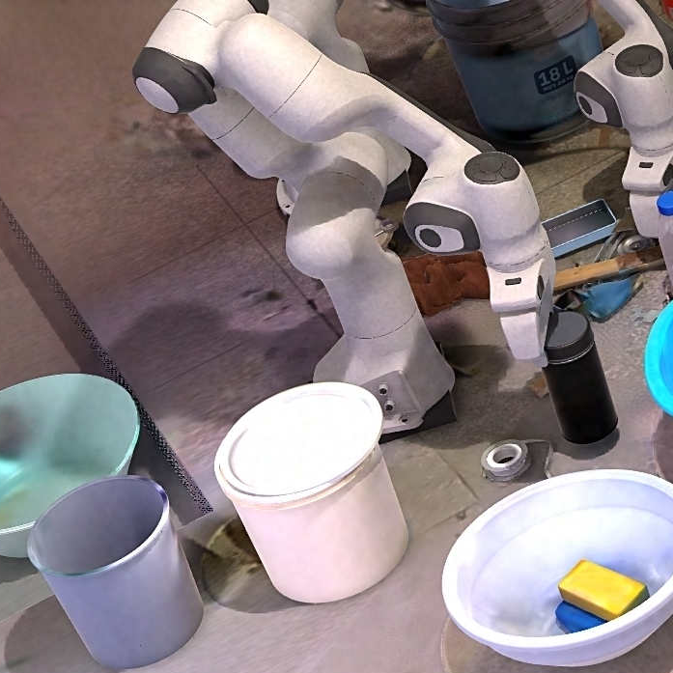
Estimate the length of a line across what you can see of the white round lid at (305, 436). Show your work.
Physical span ≈ 23.0 cm
Edges: (219, 462), (383, 414)
Span in the image = √((383 - 219)² + (462 - 414)²) = 171 px
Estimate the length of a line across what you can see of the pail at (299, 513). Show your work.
Physical span ≈ 20.5 cm
Edges: (247, 532), (391, 482)
Span in the image = √((391 - 247)² + (532 - 482)²) = 152 px
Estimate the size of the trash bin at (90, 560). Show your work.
Physical span ≈ 26.2 cm
Edges: (84, 484), (144, 666)
Span in the image = √((144 - 84)² + (666 - 484)²) = 192 px
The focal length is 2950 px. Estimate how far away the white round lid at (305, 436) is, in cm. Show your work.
Distance = focal length × physical span / span in the image = 2950 × 23.0 / 171 = 396.8 cm
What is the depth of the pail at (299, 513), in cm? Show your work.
Distance = focal length × physical span / span in the image = 2950 × 20.5 / 152 = 397.9 cm
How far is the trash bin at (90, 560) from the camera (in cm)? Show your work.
Distance = focal length × physical span / span in the image = 2950 × 26.2 / 192 = 402.6 cm
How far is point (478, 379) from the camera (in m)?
4.258
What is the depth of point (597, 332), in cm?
426.1
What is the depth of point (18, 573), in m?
4.418
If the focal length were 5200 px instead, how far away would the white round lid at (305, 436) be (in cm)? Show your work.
Distance = focal length × physical span / span in the image = 5200 × 23.0 / 171 = 699.4 cm
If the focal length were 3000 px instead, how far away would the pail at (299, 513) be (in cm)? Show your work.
Distance = focal length × physical span / span in the image = 3000 × 20.5 / 152 = 404.6 cm
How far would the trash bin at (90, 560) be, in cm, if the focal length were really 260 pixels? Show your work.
Distance = focal length × physical span / span in the image = 260 × 26.2 / 192 = 35.5 cm
